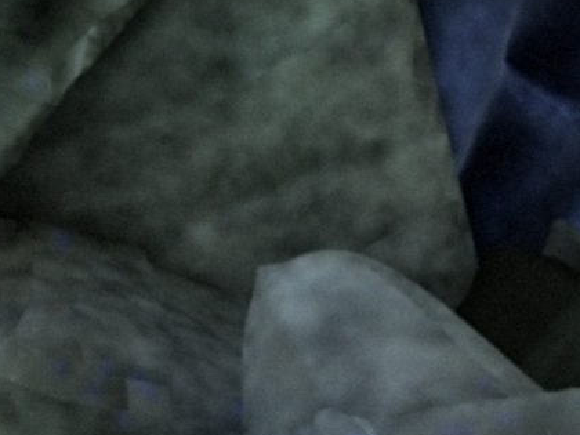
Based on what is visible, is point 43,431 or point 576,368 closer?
point 43,431

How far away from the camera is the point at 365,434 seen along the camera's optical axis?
0.280 feet

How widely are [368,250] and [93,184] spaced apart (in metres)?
0.054

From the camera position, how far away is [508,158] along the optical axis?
22.6cm

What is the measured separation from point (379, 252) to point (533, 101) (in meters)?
0.049

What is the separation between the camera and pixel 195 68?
17.8cm

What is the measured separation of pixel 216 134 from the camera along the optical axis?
183 mm

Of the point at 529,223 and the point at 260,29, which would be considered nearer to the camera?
the point at 260,29

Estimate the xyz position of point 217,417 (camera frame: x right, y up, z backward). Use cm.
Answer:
(-1.0, -2.8, -14.3)

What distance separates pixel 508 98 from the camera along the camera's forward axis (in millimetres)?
215

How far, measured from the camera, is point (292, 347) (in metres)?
0.101

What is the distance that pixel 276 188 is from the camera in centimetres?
19.0

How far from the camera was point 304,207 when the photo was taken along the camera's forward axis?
192 mm

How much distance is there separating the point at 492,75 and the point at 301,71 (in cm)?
4.2

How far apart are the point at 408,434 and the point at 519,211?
0.153 meters

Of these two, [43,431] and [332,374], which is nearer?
[332,374]

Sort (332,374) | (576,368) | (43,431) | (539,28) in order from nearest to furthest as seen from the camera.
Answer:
1. (332,374)
2. (43,431)
3. (576,368)
4. (539,28)

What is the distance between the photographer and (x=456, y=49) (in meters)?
0.194

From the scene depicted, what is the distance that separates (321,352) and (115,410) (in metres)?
0.047

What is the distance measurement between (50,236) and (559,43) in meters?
0.120

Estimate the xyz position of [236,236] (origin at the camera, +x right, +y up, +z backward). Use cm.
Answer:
(-1.0, -0.4, -19.2)

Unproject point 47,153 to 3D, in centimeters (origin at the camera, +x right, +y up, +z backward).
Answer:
(-4.2, 1.1, -17.8)

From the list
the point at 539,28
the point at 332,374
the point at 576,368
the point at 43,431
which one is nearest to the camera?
the point at 332,374
